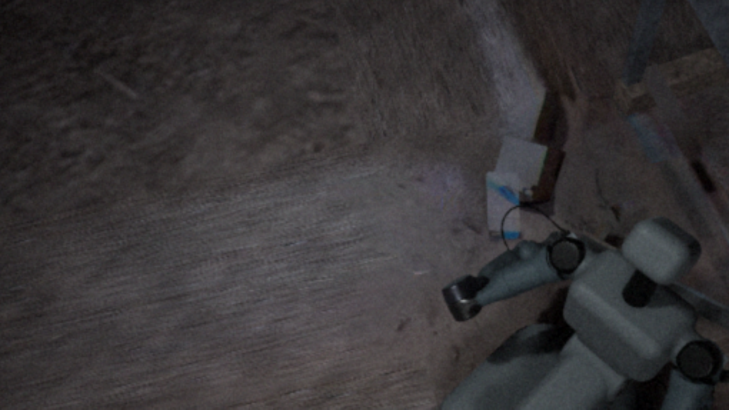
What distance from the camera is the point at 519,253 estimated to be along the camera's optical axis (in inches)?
101.75

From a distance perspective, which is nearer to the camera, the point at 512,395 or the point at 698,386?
the point at 698,386

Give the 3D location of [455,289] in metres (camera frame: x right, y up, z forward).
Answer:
(0.264, -0.245, 2.341)

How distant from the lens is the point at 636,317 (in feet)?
6.716

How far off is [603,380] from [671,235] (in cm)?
61.5

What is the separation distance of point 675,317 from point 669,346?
0.245 feet

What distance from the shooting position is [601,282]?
210.8cm

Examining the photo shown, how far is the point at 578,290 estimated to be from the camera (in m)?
2.114

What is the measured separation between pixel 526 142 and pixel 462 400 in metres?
1.215

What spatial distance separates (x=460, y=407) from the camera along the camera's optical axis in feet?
8.254

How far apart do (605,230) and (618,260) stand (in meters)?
0.853

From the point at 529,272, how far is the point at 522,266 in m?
0.028

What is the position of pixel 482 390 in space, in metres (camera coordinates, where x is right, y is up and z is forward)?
(0.372, -0.585, 2.535)

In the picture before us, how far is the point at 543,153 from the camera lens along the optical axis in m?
3.258

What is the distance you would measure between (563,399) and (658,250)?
636mm

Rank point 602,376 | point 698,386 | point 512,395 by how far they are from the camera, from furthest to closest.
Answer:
1. point 512,395
2. point 602,376
3. point 698,386

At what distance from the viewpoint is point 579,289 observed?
2.112 meters

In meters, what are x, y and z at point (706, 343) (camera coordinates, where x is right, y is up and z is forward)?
(0.852, -0.345, 2.002)

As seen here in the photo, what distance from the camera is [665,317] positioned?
204.0 centimetres

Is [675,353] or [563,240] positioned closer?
[675,353]

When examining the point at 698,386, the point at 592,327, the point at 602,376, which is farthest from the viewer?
the point at 602,376

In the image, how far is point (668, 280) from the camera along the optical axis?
1.855 m

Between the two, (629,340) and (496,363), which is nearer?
(629,340)
